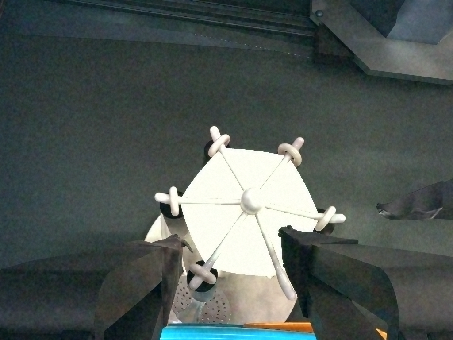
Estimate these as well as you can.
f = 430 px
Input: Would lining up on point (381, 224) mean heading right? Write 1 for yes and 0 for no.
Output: 1
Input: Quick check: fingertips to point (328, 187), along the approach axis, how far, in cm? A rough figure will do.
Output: 25 centimetres
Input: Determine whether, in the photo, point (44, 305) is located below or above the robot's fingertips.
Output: below
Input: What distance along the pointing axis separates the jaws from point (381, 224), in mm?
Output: 230 millimetres
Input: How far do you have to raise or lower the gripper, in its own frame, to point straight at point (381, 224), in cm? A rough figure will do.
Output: down by 10 centimetres
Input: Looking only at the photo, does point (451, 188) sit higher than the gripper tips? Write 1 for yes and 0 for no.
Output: 1
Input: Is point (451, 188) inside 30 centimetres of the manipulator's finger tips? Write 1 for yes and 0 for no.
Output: 1
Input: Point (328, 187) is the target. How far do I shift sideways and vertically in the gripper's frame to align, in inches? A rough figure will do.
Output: right by 4 inches; down by 3 inches
